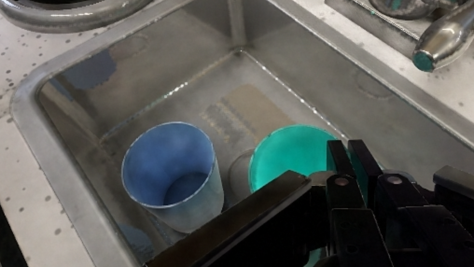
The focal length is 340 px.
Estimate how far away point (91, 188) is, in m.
0.171
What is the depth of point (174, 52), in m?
0.268
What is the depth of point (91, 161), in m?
0.206
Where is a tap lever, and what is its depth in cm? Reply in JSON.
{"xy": [457, 27], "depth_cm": 16.4}
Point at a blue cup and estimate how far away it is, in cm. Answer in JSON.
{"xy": [150, 175], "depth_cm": 21.1}
